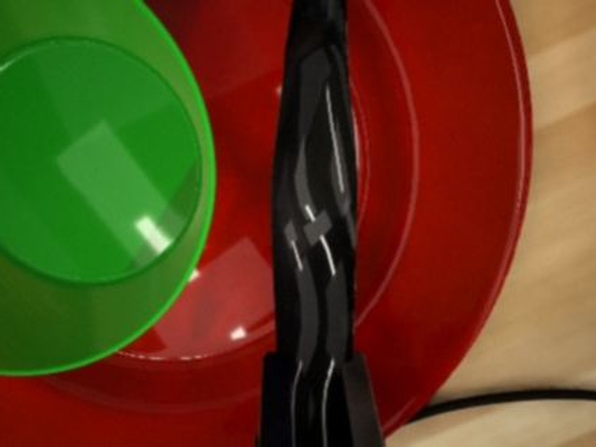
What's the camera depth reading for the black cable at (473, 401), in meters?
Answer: ~0.172 meters
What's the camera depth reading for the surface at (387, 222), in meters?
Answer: ~0.153 meters
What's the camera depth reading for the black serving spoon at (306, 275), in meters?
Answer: ~0.088 meters
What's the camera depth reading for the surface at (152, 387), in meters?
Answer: ~0.162 meters
